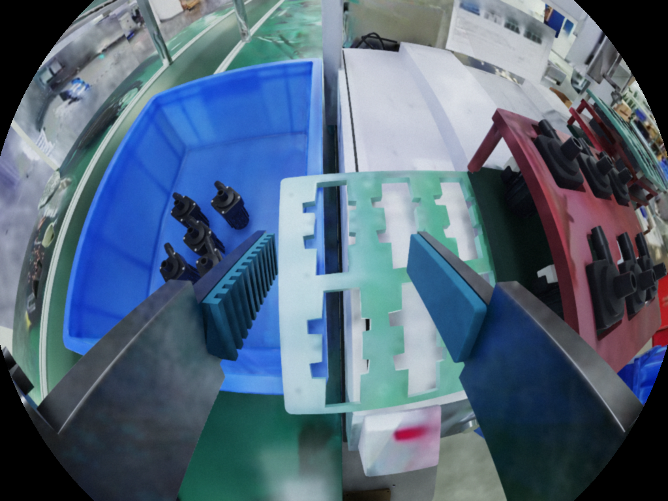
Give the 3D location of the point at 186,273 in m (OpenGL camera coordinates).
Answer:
(-0.201, -0.032, -0.284)

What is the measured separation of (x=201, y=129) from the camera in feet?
1.343

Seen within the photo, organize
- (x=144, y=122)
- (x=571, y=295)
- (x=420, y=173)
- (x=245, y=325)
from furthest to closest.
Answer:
1. (x=144, y=122)
2. (x=420, y=173)
3. (x=571, y=295)
4. (x=245, y=325)

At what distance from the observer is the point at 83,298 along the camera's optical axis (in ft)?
0.618

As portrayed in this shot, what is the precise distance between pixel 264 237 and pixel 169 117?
0.504m

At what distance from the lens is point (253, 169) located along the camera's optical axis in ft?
1.383

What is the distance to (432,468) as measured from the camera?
0.573 meters

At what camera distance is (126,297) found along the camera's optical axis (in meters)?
0.273

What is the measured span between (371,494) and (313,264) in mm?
949

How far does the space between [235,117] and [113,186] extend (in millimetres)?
269

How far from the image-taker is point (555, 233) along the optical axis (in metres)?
0.091

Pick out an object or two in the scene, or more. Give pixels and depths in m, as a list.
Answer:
- black pump [191, 239]: 0.289 m
- green cover plate [380, 353]: 0.152 m

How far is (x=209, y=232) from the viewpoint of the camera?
29.6 centimetres

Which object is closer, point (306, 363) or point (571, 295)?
point (571, 295)

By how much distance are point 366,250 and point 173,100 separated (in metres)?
0.478

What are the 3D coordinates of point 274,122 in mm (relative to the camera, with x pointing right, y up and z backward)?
(-120, 259, -428)

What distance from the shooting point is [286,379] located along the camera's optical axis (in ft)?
0.481

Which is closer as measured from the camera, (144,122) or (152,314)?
(152,314)
